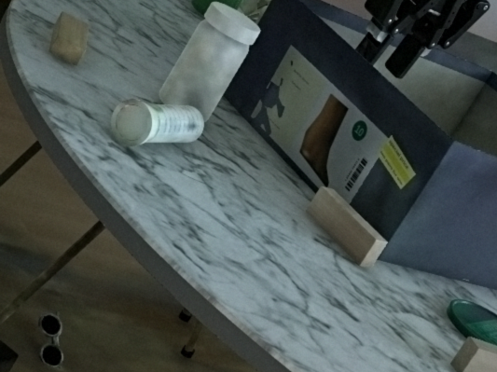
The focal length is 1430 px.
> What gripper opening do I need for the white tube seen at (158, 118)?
2.8 cm
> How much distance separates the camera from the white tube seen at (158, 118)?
104.6 cm
